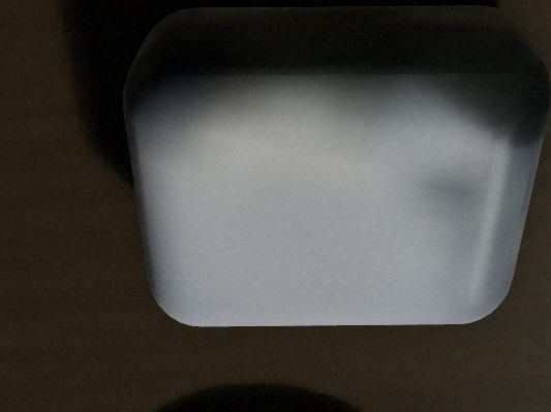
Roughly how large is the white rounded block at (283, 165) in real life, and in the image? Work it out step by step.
Real size ≈ 6.1 cm
Endpoints: (131, 167), (537, 164)
Size in pixels = √((537 − 131)² + (167 − 164)²) = 406 px
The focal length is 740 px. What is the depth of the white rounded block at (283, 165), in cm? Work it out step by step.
Depth = focal length × real size ÷ size in pixels = 740 × 6.1 ÷ 406 = 11.1 cm
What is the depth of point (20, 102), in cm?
13.6
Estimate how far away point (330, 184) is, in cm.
11.0
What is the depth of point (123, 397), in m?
0.181
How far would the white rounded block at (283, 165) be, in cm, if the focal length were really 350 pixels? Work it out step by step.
Depth = focal length × real size ÷ size in pixels = 350 × 6.1 ÷ 406 = 5.3 cm
